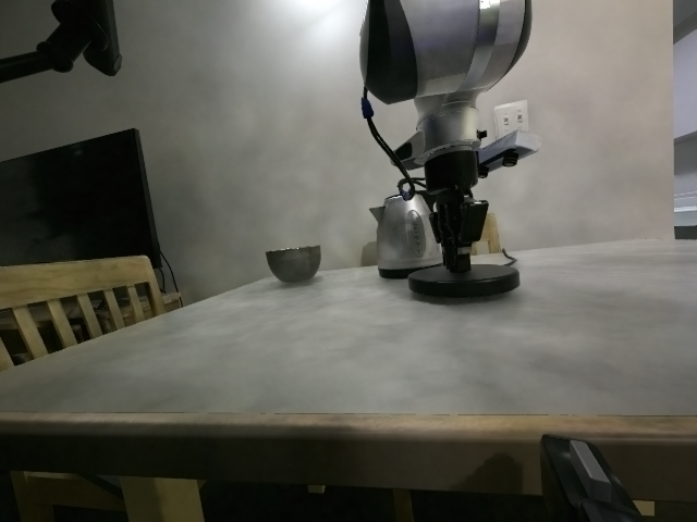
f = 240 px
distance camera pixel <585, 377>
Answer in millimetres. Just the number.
152
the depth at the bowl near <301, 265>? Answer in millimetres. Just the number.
656
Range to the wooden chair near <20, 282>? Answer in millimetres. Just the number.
591
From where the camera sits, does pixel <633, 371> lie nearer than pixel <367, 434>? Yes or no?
no
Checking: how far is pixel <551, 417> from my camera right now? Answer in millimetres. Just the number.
126
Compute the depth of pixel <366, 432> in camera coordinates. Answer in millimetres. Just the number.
131
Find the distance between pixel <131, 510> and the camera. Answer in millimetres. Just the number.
312
